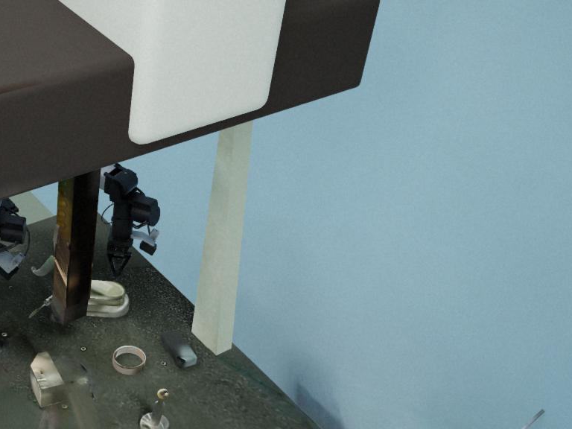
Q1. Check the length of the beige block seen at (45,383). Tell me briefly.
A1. 0.13 metres, roughly.

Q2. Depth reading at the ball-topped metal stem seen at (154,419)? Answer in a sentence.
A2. The ball-topped metal stem seen at (154,419) sits about 2.55 metres away.

